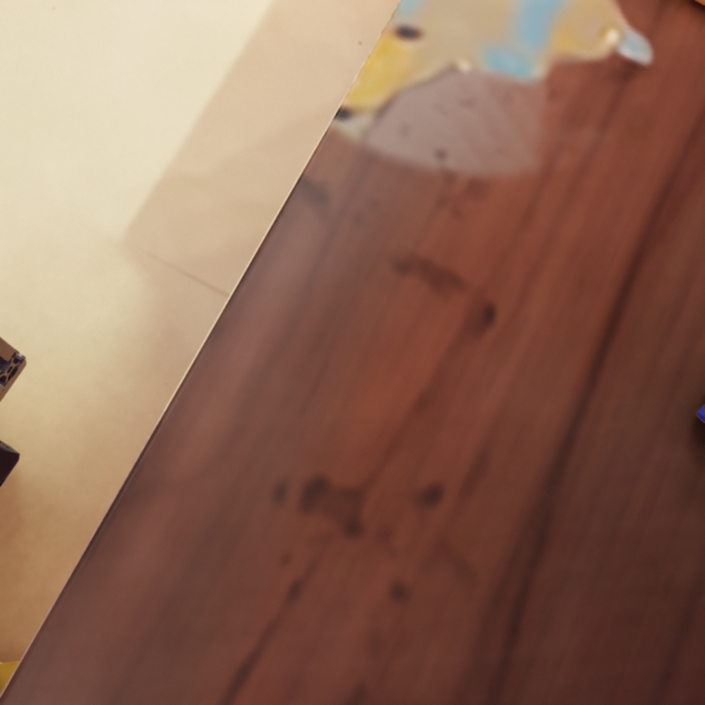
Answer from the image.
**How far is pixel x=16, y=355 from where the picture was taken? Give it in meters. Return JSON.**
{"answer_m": 0.634}

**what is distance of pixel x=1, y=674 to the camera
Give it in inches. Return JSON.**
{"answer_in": 29.2}

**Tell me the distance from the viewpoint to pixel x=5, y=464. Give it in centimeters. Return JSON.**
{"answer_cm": 77.9}

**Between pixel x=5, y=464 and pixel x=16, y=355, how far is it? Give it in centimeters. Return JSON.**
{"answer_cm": 19.4}

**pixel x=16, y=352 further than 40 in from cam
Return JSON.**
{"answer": false}

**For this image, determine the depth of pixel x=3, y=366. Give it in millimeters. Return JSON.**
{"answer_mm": 618}

